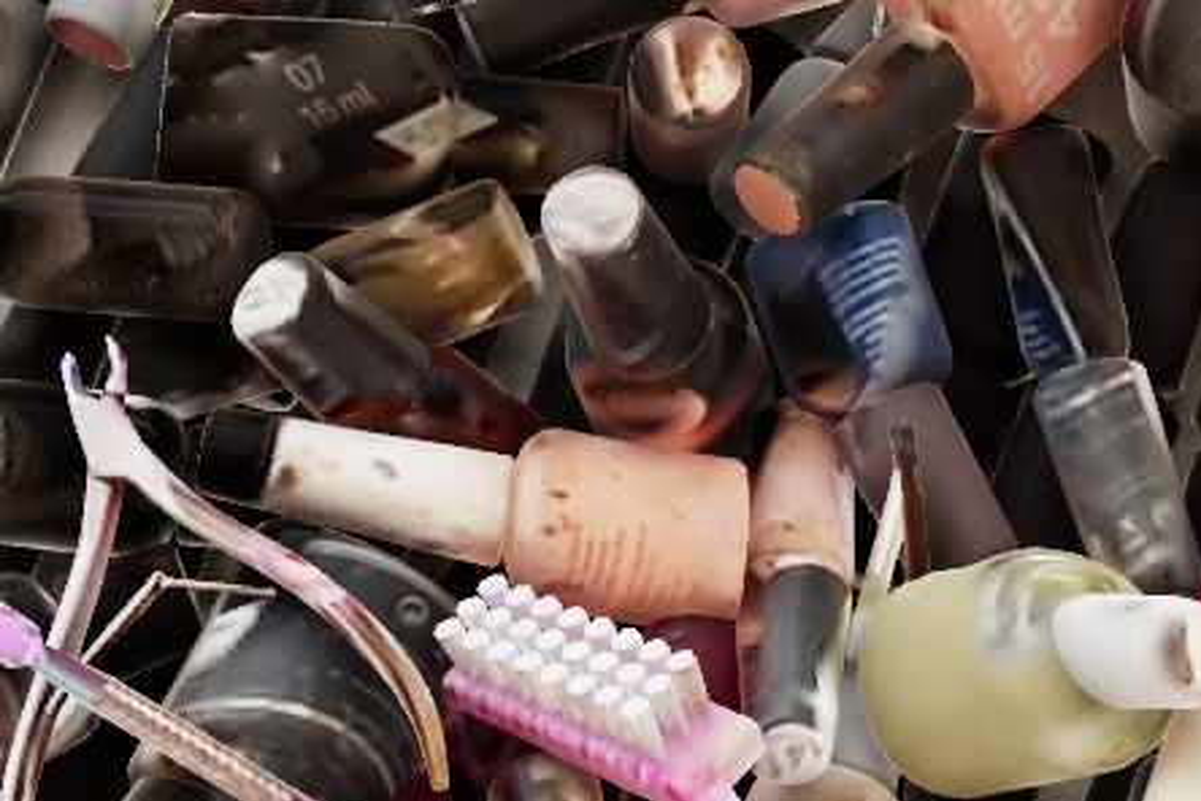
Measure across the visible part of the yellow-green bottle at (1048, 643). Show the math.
Real span ≈ 3.2 cm
Endpoints: (1029, 549), (1075, 778)
Span in the image = √((1075 − 1029)² + (778 − 549)²) = 234 px
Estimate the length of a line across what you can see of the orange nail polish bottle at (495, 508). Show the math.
Real span ≈ 8.0 cm
Endpoints: (197, 457), (746, 551)
Span in the image = √((746 − 197)² + (551 − 457)²) = 557 px
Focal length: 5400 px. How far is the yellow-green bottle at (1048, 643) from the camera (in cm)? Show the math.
Distance = focal length × real span ÷ span in the image = 5400 × 3.2 ÷ 234 = 73.8 cm
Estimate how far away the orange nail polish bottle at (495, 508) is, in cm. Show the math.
Distance = focal length × real span ÷ span in the image = 5400 × 8.0 ÷ 557 = 77.6 cm
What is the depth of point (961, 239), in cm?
81.2
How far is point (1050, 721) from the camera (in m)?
0.738
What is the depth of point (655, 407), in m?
0.780
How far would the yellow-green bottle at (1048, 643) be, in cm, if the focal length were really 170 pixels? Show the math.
Distance = focal length × real span ÷ span in the image = 170 × 3.2 ÷ 234 = 2.3 cm
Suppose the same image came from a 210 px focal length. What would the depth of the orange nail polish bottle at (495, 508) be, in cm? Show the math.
Distance = focal length × real span ÷ span in the image = 210 × 8.0 ÷ 557 = 3.0 cm
